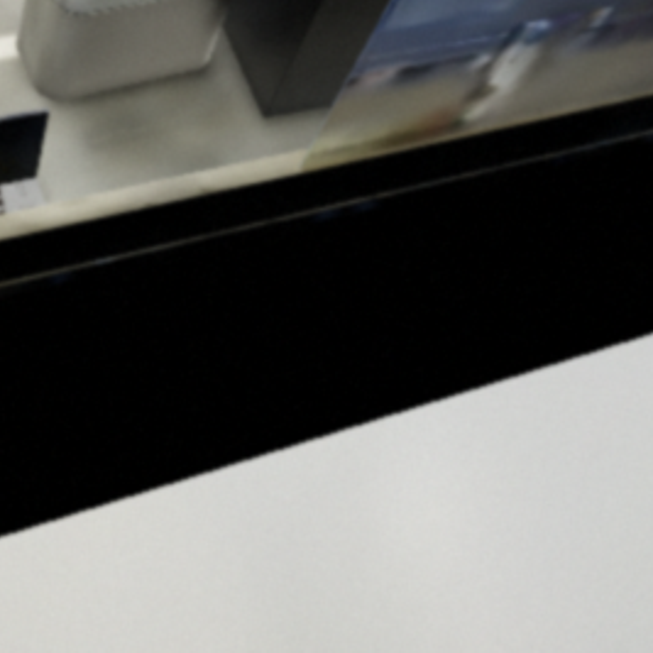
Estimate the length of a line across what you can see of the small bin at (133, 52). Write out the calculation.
True span ≈ 24.1 cm
Edges: (17, 27), (212, 45)
Apparent span = √((212 - 17)² + (45 - 27)²) = 196 px
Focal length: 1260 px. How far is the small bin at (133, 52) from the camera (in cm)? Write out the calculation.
Distance from the camera = focal length · true span / apparent span = 1260 · 24.1 / 196 = 154.9 cm
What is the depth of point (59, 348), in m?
1.45
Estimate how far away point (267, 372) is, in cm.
184.6
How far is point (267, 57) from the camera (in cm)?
153.6
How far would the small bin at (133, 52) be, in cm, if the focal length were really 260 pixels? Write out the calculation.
Distance from the camera = focal length · true span / apparent span = 260 · 24.1 / 196 = 32.0 cm
